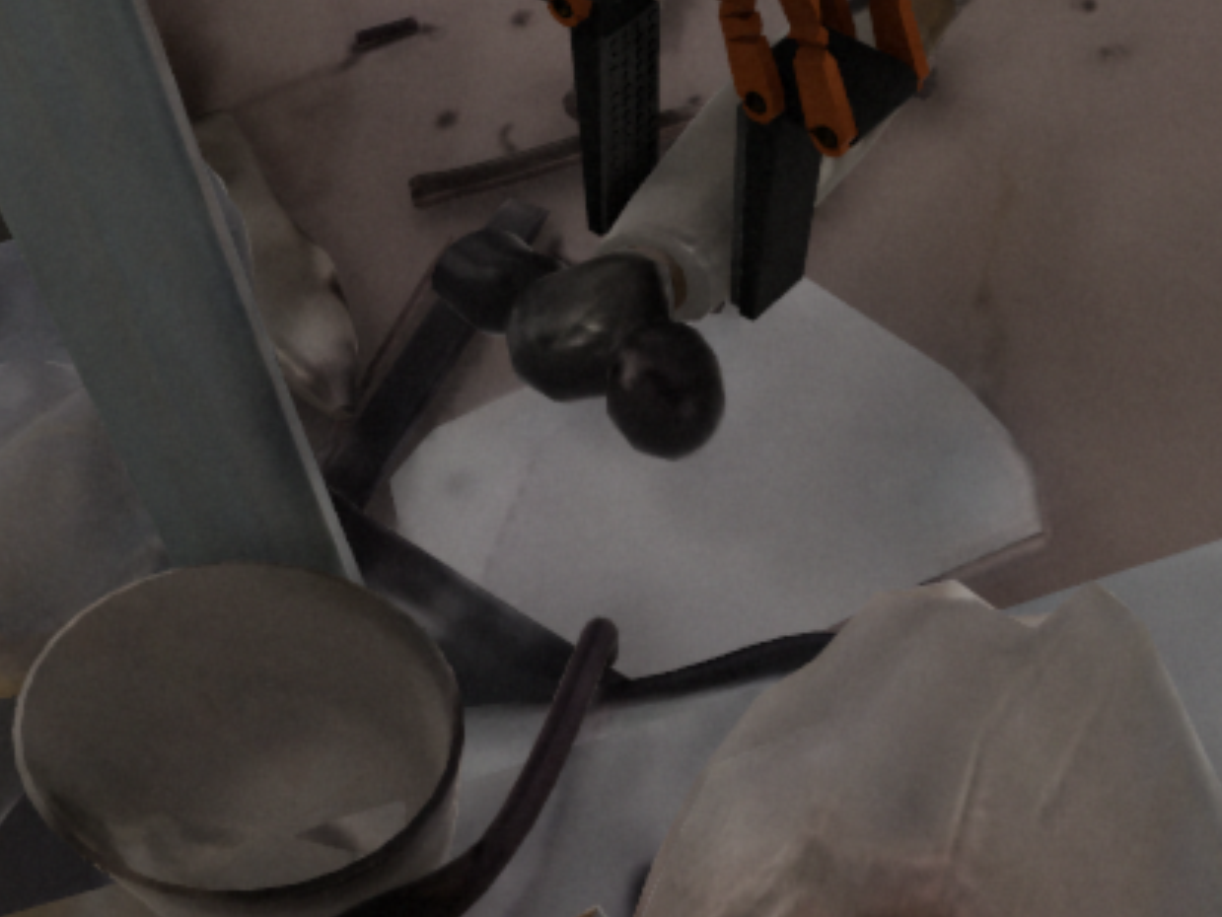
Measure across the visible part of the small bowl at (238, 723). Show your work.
Physical size ≈ 8.3 cm
Edges: (74, 849), (431, 636)
Size in the image = √((431 - 74)² + (849 - 636)²) = 416 px
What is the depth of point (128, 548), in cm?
49.4
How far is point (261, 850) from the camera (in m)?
0.465
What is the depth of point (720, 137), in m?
0.545
